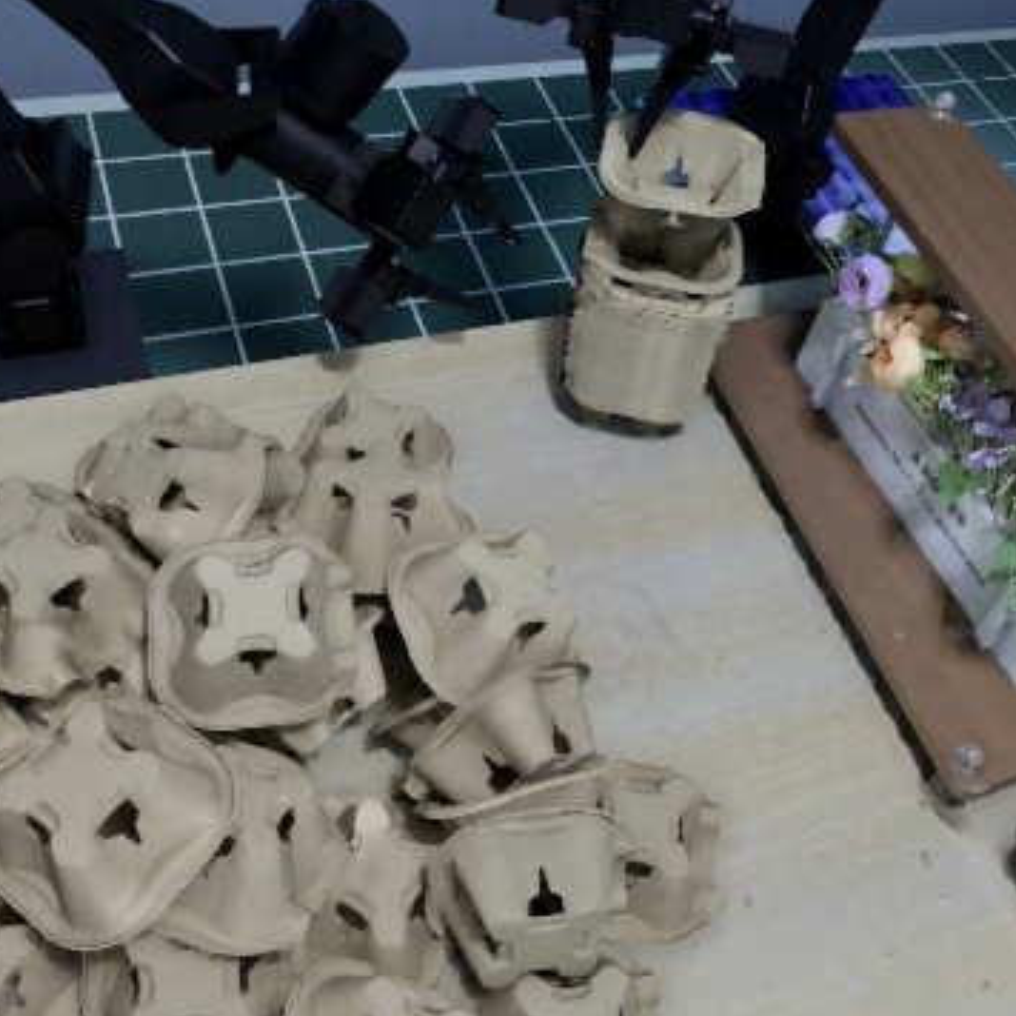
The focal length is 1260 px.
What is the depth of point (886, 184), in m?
0.826
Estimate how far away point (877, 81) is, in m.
1.929
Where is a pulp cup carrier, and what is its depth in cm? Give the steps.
Pixel: (509, 729)
Endpoints: (408, 760), (584, 707)
Apparent size = sqrt((584 - 408)**2 + (760 - 707)**2) = 184 px
Actual size ~ 10.3 cm
Distance = focal length * actual size / apparent size = 1260 * 10.3 / 184 = 70.5 cm
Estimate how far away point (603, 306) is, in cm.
86.4
